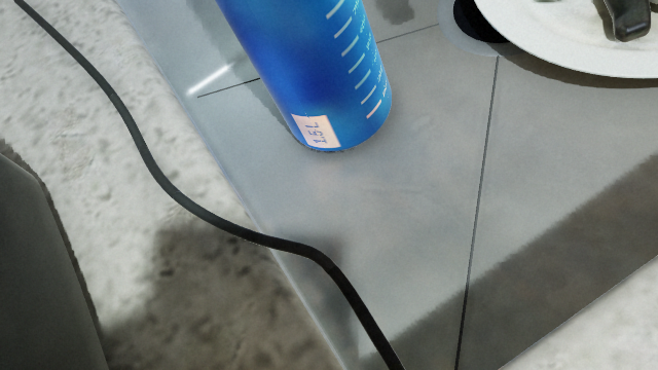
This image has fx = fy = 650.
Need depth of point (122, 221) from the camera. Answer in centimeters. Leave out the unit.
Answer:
32.3
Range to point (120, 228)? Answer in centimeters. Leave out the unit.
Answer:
32.1
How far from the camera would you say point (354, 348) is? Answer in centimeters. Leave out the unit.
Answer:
42.6
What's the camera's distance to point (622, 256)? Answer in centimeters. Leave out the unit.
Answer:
40.7
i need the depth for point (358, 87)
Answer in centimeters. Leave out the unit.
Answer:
45.5
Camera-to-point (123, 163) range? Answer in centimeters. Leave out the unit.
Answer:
34.2
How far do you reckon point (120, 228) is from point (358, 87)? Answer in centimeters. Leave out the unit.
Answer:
20.4
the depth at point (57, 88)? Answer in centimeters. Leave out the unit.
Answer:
39.0
